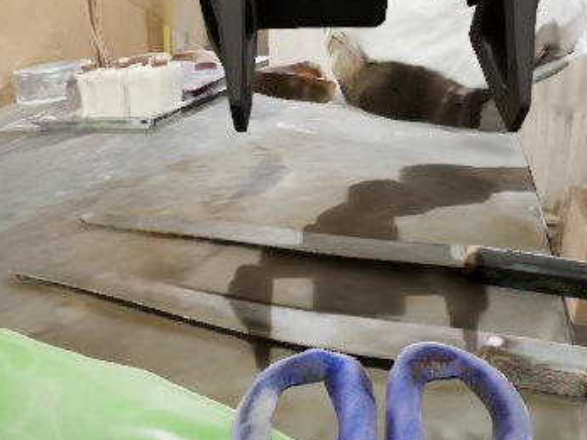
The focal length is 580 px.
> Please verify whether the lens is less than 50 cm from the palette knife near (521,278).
Yes.
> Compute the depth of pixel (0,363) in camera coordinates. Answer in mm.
155 mm.
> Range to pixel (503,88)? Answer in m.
0.173 m.
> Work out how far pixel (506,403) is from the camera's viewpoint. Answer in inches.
4.1 in.
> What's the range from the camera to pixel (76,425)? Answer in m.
0.140 m.
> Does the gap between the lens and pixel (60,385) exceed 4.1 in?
Yes.
